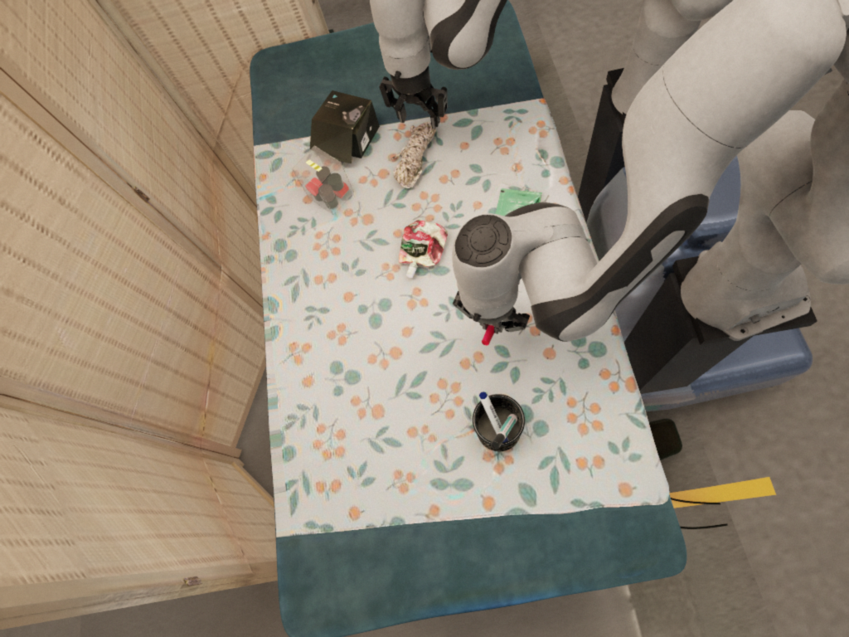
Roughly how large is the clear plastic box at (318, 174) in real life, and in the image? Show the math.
Actual size ≈ 13.6 cm
Endpoints: (301, 158), (346, 200)
Size in the image = √((346 − 301)² + (200 − 158)²) = 62 px
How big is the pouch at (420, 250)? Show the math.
Actual size ≈ 10.6 cm
Endpoints: (415, 268), (428, 222)
Size in the image = √((428 − 415)² + (268 − 222)²) = 48 px
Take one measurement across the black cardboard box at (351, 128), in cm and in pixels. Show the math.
Actual size ≈ 14.7 cm
Endpoints: (315, 114), (372, 137)
Size in the image = √((372 − 315)² + (137 − 114)²) = 61 px
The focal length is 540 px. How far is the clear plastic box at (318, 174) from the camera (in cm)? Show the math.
Distance = focal length × actual size ÷ size in the image = 540 × 13.6 ÷ 62 = 118.5 cm
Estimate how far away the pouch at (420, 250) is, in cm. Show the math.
Distance = focal length × actual size ÷ size in the image = 540 × 10.6 ÷ 48 = 119.2 cm
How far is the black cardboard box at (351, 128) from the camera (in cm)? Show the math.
Distance = focal length × actual size ÷ size in the image = 540 × 14.7 ÷ 61 = 130.1 cm
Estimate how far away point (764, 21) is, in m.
0.418
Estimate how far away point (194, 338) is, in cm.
148.8
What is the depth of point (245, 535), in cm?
129.4
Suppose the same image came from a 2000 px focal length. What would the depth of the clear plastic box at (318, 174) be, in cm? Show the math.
Distance = focal length × actual size ÷ size in the image = 2000 × 13.6 ÷ 62 = 438.7 cm
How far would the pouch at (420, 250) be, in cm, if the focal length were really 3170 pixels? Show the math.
Distance = focal length × actual size ÷ size in the image = 3170 × 10.6 ÷ 48 = 700.0 cm
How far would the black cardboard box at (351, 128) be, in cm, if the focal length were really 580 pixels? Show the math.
Distance = focal length × actual size ÷ size in the image = 580 × 14.7 ÷ 61 = 139.8 cm
